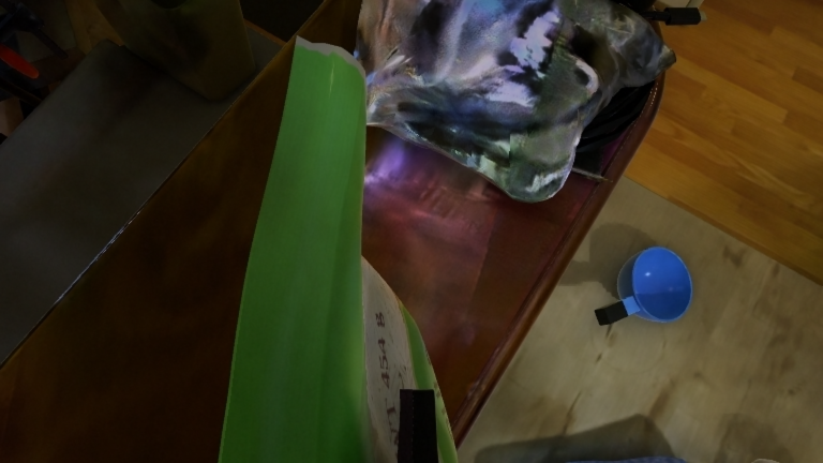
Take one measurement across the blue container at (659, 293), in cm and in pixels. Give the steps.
Physical span ≈ 5.9 cm
Edge pixels: (640, 251), (644, 319)
Span in the image = √((644 - 640)² + (319 - 251)²) = 68 px
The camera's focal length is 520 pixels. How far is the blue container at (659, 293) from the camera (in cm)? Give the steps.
Depth = focal length · physical span / span in the image = 520 · 5.9 / 68 = 45.1 cm
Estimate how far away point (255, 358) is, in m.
0.075
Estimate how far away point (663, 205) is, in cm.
53.2
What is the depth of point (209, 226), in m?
0.364
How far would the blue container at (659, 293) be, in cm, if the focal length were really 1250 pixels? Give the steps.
Depth = focal length · physical span / span in the image = 1250 · 5.9 / 68 = 108.5 cm
